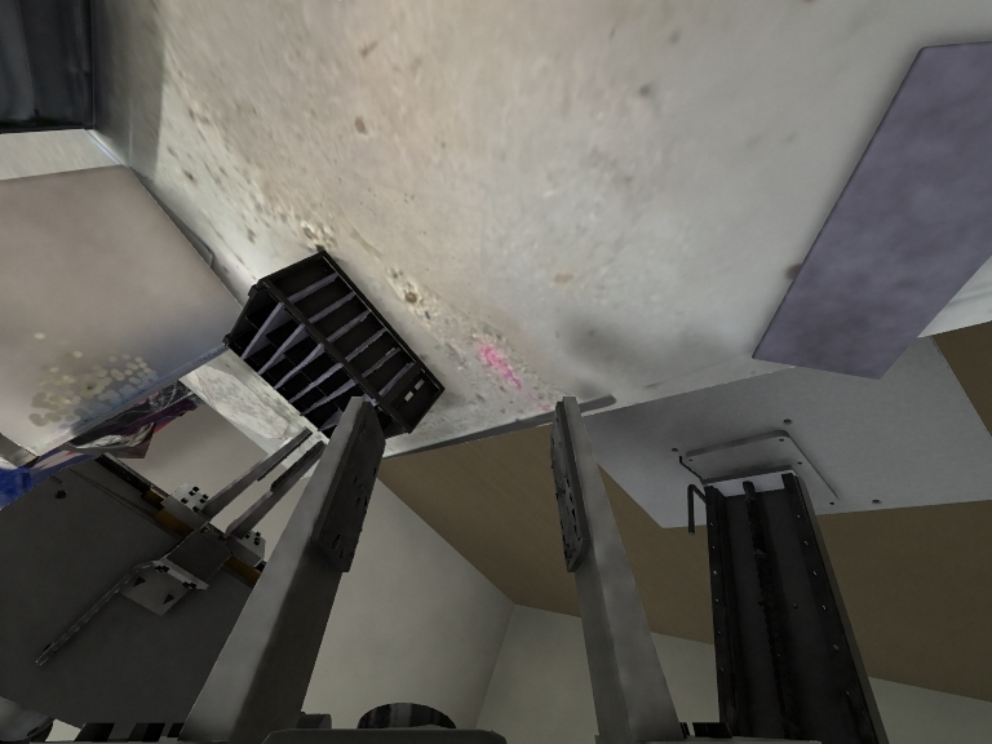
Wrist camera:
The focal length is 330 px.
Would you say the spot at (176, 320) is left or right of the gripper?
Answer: The answer is left.
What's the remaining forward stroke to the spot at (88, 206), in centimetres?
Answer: 17.8 cm or so.
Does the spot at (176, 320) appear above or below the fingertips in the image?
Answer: In the image, the spot at (176, 320) is above the fingertips.
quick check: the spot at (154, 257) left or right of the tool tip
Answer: Looks like left.
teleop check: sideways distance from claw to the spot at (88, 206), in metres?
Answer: Around 0.278 m left.
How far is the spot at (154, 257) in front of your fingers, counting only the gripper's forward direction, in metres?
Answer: 0.179 m ahead.
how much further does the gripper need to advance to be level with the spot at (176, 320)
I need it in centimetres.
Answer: Estimated 15.2 cm.
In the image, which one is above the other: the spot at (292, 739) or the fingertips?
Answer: The fingertips appear above the spot at (292, 739) in the image.
